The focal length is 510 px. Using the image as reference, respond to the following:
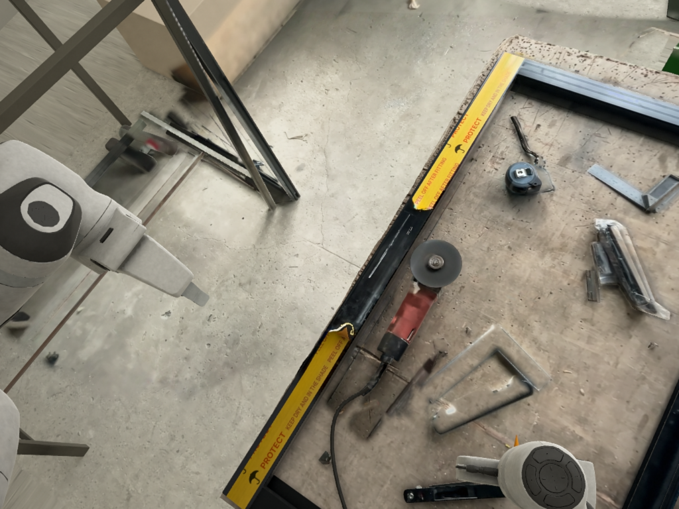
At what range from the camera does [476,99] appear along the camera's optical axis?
119.3 cm

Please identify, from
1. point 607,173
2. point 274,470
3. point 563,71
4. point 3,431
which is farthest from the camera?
point 563,71

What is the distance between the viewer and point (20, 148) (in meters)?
0.576

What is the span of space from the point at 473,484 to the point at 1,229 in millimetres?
818

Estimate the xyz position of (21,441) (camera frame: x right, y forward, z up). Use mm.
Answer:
(-960, 1533, -566)

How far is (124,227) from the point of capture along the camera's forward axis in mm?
591

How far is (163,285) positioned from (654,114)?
1.080m

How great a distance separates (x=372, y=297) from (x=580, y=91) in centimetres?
67.3

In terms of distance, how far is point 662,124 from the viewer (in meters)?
1.097

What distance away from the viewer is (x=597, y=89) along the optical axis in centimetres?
115.2

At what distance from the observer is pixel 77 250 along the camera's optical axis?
0.612 meters

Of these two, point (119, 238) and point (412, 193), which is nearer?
point (119, 238)

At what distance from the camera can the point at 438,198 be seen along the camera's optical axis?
1.110 m

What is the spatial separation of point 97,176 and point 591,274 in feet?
5.951

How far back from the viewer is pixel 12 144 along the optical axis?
1.878ft

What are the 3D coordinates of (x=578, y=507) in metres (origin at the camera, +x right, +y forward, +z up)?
(0.269, 0.570, -0.284)

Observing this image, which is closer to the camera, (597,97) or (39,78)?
(39,78)
